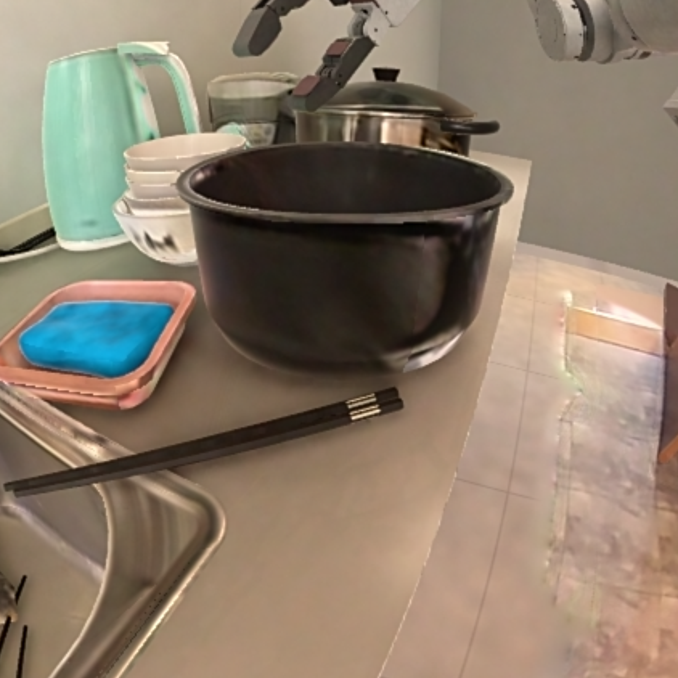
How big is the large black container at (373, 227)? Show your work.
Physical size ≈ 18.2 cm
Opposite edges: (197, 261), (489, 261)
Size in pixels = 489 - 197 = 292 px
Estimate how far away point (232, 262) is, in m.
0.249
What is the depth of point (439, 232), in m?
0.231
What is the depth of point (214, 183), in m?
0.339
